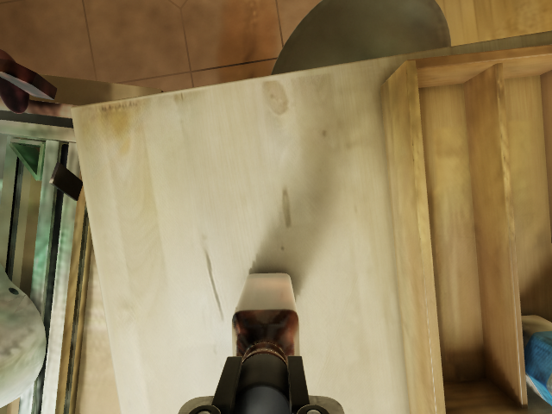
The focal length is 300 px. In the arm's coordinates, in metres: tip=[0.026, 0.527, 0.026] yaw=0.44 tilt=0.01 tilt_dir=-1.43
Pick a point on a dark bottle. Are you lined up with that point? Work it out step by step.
Dark bottle: pixel (272, 334)
Where the gripper would land: (270, 292)
Gap right in the picture ≈ 0.003 m
Gap up in the picture ≈ 0.012 m, ignoring height (the point only appears below the landing spot because of the viewpoint)
Picture right, in the arm's axes = (cos(yaw), sin(yaw)) = (cos(0.44), sin(0.44)) = (0.905, 0.426)
Picture up, in the arm's axes = (-sin(yaw), cos(yaw)) = (-0.426, 0.905)
Move = gap right × picture right + gap up × picture up = 0.003 × (0.905, 0.426) + 0.012 × (-0.426, 0.905) = (-0.002, 0.012) m
Target = tip + move = (0.026, 0.527) + (-0.002, 0.012) = (0.024, 0.539) m
Length of the move = √((-0.002)² + 0.012²) = 0.012 m
Lined up (within 0.02 m)? 0.012 < 0.02, so yes
